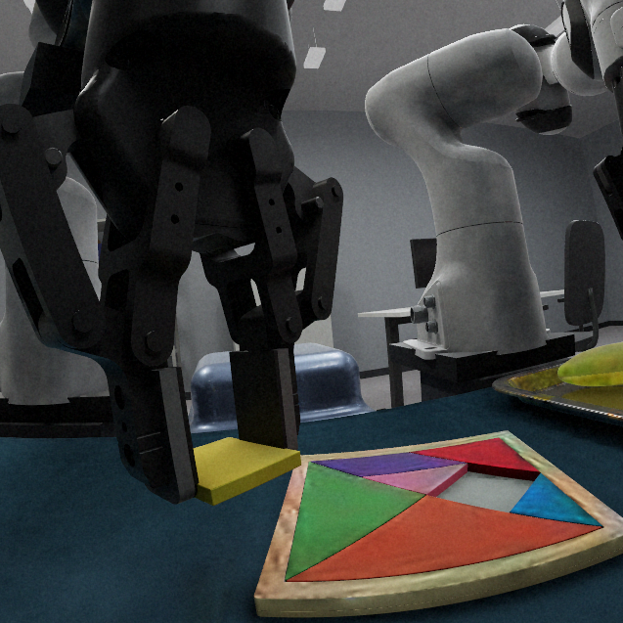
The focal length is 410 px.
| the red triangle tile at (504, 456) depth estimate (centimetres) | 17.3 |
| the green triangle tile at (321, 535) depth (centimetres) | 12.9 |
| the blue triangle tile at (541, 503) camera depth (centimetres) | 12.3 |
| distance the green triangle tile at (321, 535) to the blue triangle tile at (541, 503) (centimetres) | 8.1 |
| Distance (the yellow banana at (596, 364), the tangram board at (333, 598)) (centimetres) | 26.4 |
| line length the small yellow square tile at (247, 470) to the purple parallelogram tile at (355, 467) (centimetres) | 9.6 |
